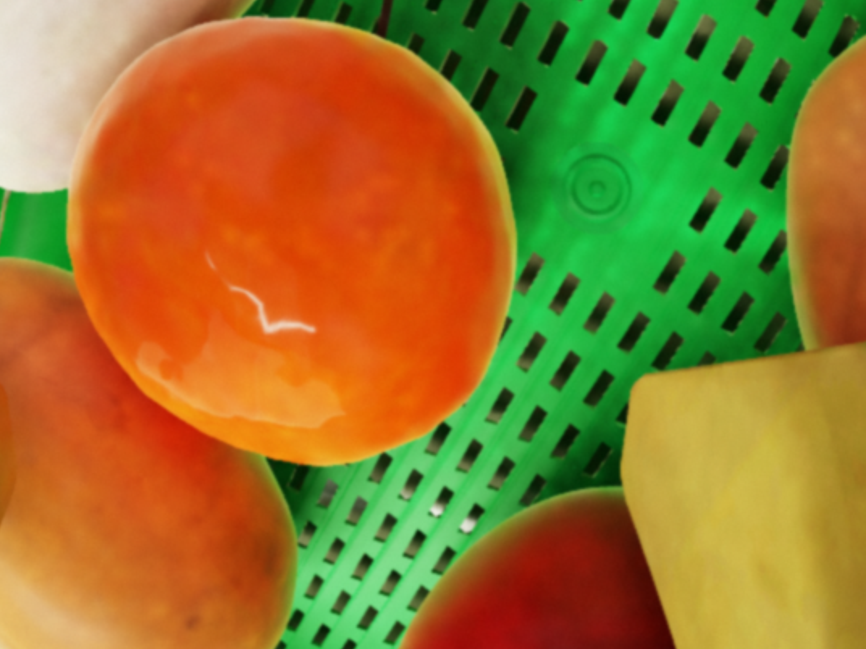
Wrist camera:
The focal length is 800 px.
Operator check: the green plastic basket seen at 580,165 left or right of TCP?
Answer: right
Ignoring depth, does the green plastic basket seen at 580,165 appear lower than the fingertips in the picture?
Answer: no
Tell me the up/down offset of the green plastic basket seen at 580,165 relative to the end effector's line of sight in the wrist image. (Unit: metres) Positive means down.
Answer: -0.029
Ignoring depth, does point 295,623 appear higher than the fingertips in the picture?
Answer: no
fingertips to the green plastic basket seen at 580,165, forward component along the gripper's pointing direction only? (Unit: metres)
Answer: 0.038
